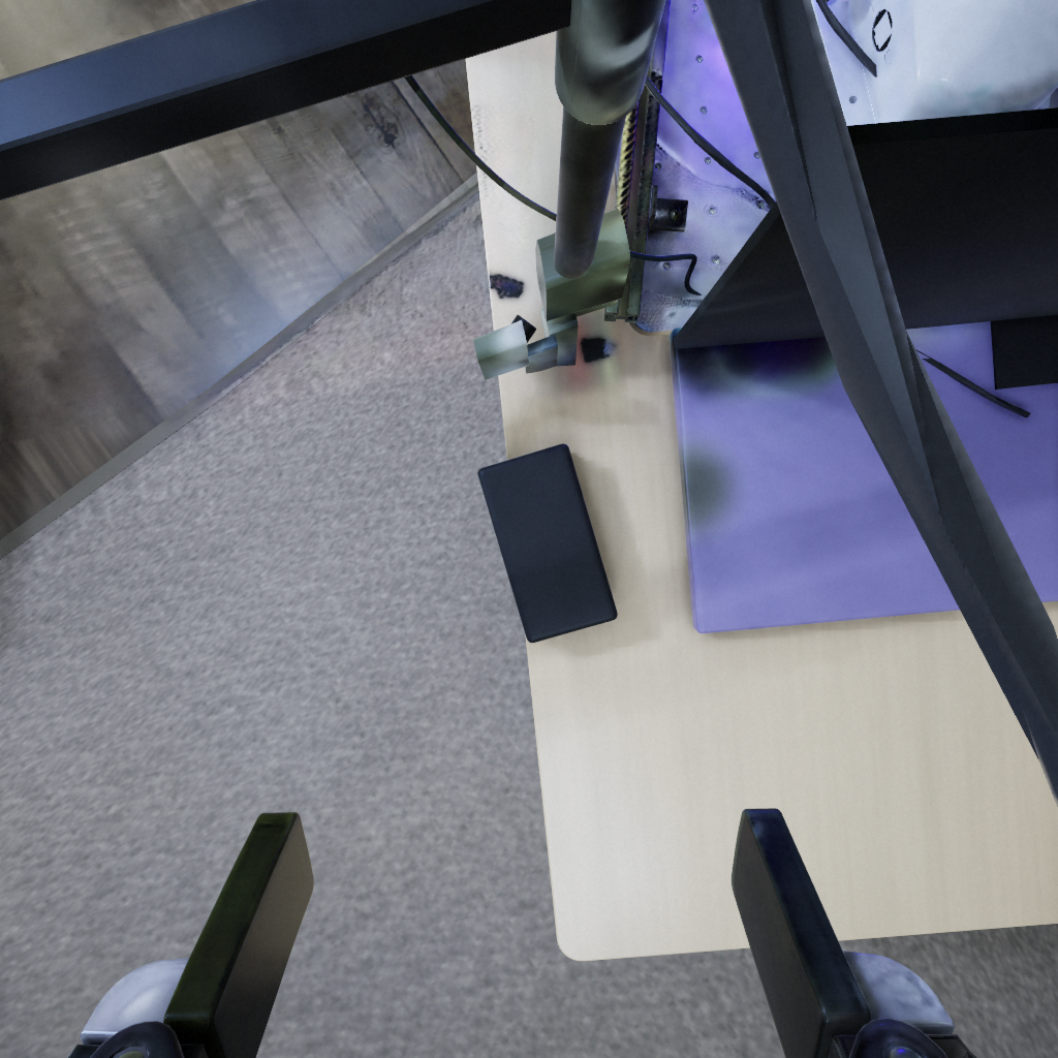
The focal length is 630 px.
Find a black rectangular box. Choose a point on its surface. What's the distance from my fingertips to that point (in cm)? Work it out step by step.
Where the fingertips would meet: at (521, 794), depth ≈ 13.7 cm
Black rectangular box: at (531, 509), depth ≈ 48.8 cm
Ahead = object depth - fingertip depth = 48.8 - 13.7 = 35.1 cm
Right of the fingertips ≈ 0.4 cm
Down from the fingertips ≈ -7.3 cm
Distance = √(ahead² + right² + down²) = √(35.1² + 0.4² + (-7.3)²) = 35.9 cm
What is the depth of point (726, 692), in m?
0.539
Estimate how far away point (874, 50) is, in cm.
43.8
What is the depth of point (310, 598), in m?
1.293
